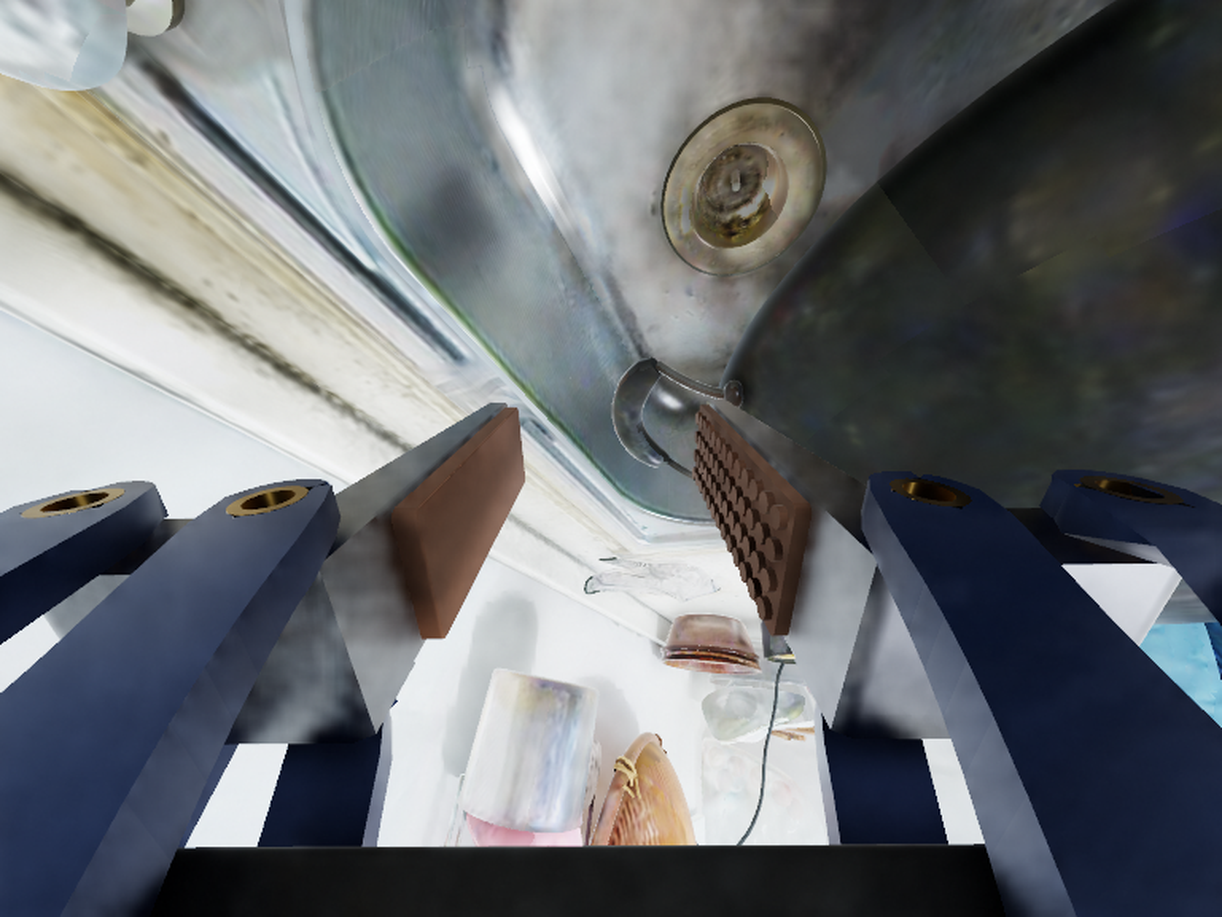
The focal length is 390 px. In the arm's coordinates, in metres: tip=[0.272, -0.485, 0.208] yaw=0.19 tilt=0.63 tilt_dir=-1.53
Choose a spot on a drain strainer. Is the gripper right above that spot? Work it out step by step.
Drain strainer: at (745, 193)
Spot straight below the gripper: (650, 110)
Error right in the image: about 0.078 m
Error up in the image: about -0.061 m
Image right, in the arm's axes = (cos(yaw), sin(yaw)) = (cos(0.19), sin(0.19)) = (0.982, 0.189)
Image up, in the arm's axes = (-sin(yaw), cos(yaw)) = (-0.189, 0.982)
Move = error right * image right + error up * image up = 0.078 * (0.982, 0.189) + (-0.061) * (-0.189, 0.982) = (0.088, -0.045) m
New position = tip + move = (0.272, -0.485) + (0.088, -0.045) = (0.360, -0.530) m
Distance to move = sqrt(0.088^2 + (-0.045)^2) = 0.099 m
Lined up (within 0.02 m)? 0.099 >= 0.02, so no
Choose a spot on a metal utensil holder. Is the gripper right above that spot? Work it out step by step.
Metal utensil holder: at (540, 779)
Spot straight below the gripper: (650, 110)
Error right in the image: about -0.041 m
Error up in the image: about -0.263 m
Image right, in the arm's axes = (cos(yaw), sin(yaw)) = (cos(0.19), sin(0.19)) = (0.982, 0.189)
Image up, in the arm's axes = (-sin(yaw), cos(yaw)) = (-0.189, 0.982)
Move = error right * image right + error up * image up = -0.041 * (0.982, 0.189) + (-0.263) * (-0.189, 0.982) = (0.009, -0.266) m
New position = tip + move = (0.272, -0.485) + (0.009, -0.266) = (0.281, -0.751) m
Distance to move = sqrt(0.009^2 + (-0.266)^2) = 0.266 m
Lined up (within 0.02 m)? 0.266 >= 0.02, so no
